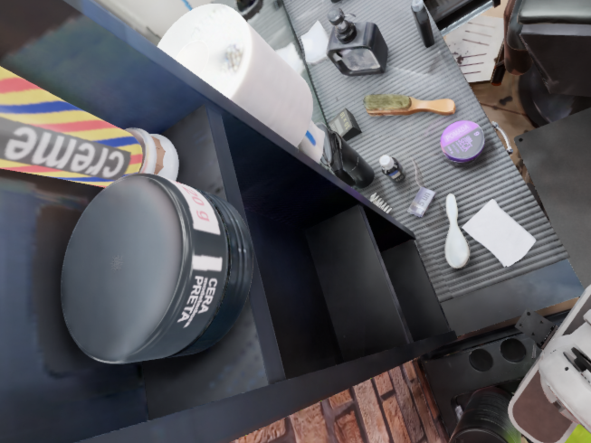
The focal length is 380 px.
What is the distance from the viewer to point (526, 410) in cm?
33.0

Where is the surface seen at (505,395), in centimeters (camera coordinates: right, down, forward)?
(34.4, 28.5, 59.5)

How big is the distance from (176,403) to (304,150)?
0.26 m

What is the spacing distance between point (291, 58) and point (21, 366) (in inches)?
31.18

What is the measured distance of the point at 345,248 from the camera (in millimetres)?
468

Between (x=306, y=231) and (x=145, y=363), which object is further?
(x=306, y=231)

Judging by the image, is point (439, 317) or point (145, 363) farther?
point (439, 317)

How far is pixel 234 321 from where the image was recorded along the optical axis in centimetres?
19.7

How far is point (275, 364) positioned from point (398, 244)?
55.4 centimetres

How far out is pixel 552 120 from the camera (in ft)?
4.72

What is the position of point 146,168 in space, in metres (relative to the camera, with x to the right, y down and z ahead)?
(-0.086, -0.031, 0.226)

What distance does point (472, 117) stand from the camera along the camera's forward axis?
0.70m

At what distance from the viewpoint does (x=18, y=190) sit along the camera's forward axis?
0.21 m

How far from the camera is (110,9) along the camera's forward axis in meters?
0.34

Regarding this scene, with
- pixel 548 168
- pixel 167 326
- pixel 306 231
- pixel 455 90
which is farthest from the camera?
pixel 548 168

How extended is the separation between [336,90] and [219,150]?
703 mm

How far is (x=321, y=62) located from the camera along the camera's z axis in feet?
3.00

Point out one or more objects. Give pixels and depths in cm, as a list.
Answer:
- black wax jar (128, 240): 18.5 cm
